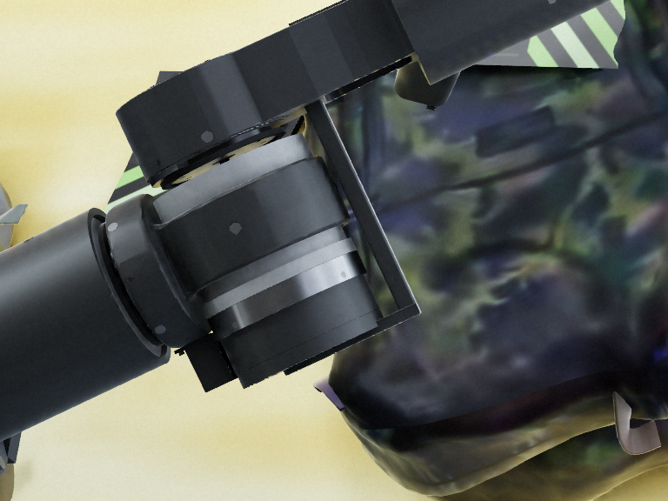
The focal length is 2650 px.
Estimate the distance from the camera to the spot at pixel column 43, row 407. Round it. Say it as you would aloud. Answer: One hundred fifty-six centimetres.
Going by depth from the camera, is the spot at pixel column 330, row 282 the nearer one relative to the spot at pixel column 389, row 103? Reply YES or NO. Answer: YES.
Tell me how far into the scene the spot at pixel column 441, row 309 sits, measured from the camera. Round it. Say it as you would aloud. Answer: Two hundred six centimetres.
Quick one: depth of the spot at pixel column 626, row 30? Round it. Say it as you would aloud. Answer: Two hundred thirteen centimetres.
